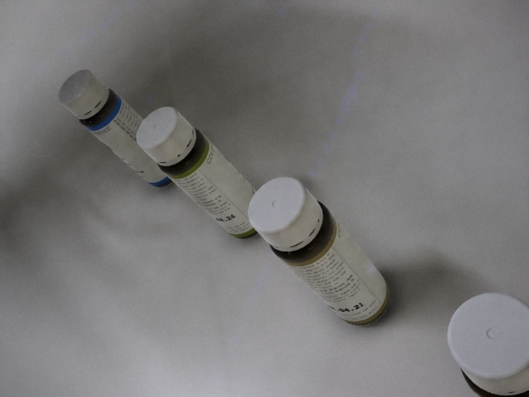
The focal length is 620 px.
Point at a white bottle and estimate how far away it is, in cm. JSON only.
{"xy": [327, 259], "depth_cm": 20.9}
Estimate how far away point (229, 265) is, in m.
0.30
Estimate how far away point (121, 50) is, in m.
0.47
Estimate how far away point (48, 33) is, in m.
0.55
